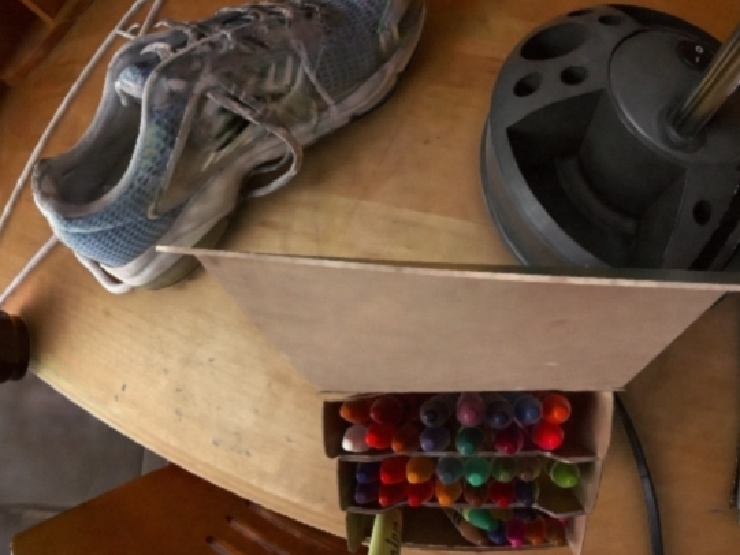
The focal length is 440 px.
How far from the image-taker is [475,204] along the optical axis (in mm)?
230

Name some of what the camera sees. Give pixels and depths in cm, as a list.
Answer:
- grey blue sneaker (159, 192): 19.9 cm
- green crayon (385, 546): 9.5 cm
- black desk lamp (621, 182): 16.5 cm
- black lamp cord (642, 468): 17.6 cm

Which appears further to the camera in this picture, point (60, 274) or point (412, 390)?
point (60, 274)

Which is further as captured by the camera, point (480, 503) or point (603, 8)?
point (603, 8)

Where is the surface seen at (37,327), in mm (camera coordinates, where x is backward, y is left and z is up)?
(-304, 289, -42)

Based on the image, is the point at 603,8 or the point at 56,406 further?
the point at 56,406

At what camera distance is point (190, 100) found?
173 mm

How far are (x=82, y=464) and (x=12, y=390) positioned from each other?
26.9cm

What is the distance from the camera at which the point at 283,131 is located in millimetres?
194

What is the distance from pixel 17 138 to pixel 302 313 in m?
0.522

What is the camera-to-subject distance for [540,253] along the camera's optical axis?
0.183m

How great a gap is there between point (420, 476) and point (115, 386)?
0.252 m

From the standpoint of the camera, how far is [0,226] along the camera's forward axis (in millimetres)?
341

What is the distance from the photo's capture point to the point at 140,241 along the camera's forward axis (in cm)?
21.4

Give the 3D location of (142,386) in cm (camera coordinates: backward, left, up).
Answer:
(-26.3, 15.4, -7.2)

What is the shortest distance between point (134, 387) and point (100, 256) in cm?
10.2

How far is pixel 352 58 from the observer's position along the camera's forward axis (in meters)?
0.214

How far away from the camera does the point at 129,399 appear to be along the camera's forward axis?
0.265 m
